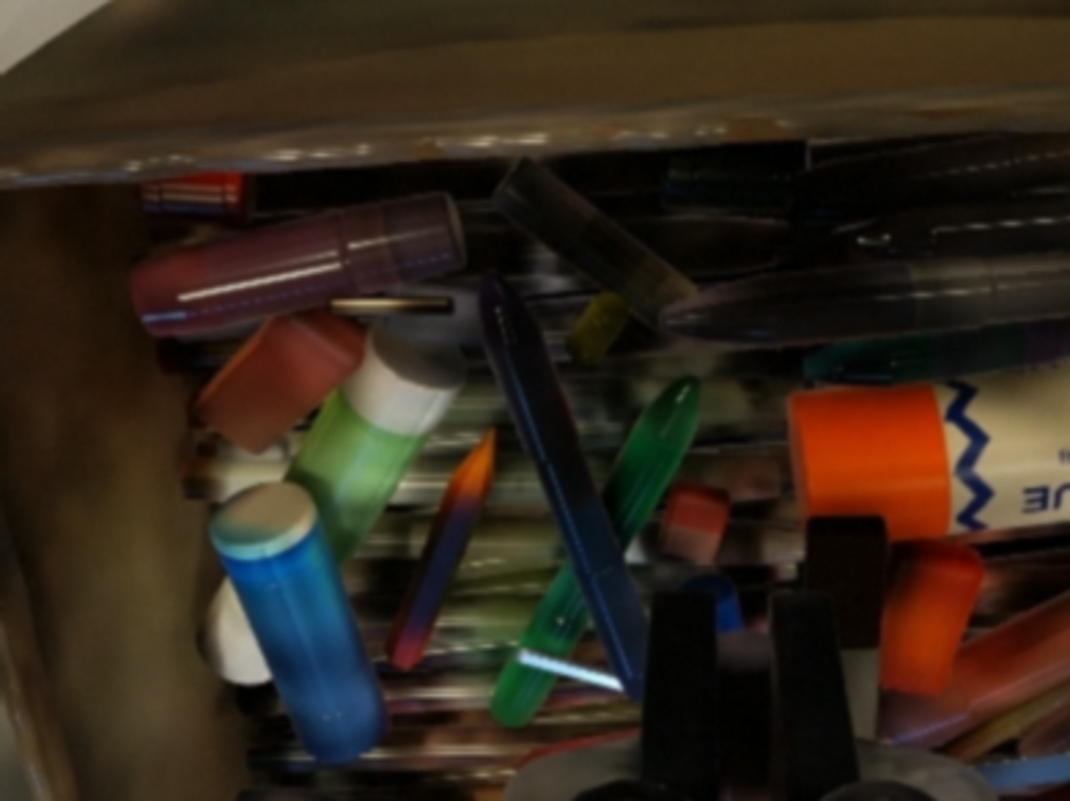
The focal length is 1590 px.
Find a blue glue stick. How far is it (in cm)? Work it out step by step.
Pixel: (294, 558)
Opposite edges: (255, 641), (350, 603)
Size in the image = √((350 − 255)² + (641 − 603)²) = 102 px
Real size ≈ 1.6 cm
Depth = focal length × real size / size in the image = 1590 × 1.6 / 102 = 24.9 cm
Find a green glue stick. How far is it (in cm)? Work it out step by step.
Pixel: (390, 404)
Opposite edges: (321, 412), (411, 468)
Size in the image = √((411 − 321)² + (468 − 412)²) = 106 px
Real size ≈ 1.6 cm
Depth = focal length × real size / size in the image = 1590 × 1.6 / 106 = 24.0 cm
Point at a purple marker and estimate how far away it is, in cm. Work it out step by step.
Pixel: (168, 297)
Opposite edges: (134, 301), (460, 227)
Size in the image = √((460 − 134)² + (301 − 227)²) = 334 px
Real size ≈ 4.7 cm
Depth = focal length × real size / size in the image = 1590 × 4.7 / 334 = 22.4 cm
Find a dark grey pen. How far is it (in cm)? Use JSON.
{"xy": [791, 322], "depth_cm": 21.5}
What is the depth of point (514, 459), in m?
0.28
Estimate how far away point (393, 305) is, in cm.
22.6
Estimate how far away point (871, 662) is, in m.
0.26
